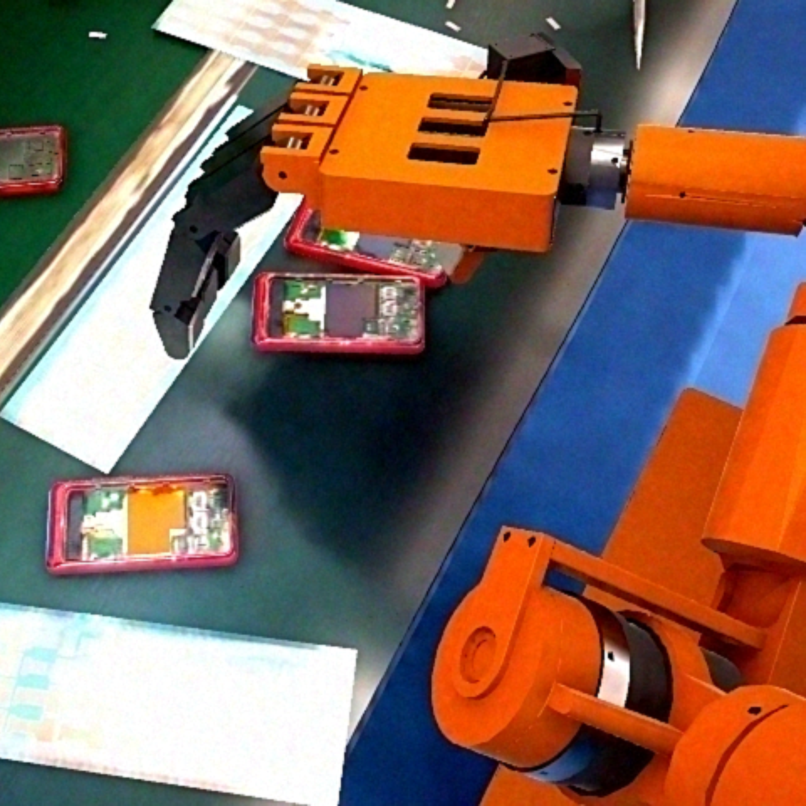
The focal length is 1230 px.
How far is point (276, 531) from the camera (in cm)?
80.6
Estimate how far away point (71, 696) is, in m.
0.75
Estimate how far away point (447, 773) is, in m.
1.41
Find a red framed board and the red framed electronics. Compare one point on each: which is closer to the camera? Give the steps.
Red framed board: at (324, 323), depth ~ 88.0 cm
Red framed electronics: at (29, 151), depth ~ 98.4 cm
Depths: 88.0 < 98.4
Closer to the camera: red framed board
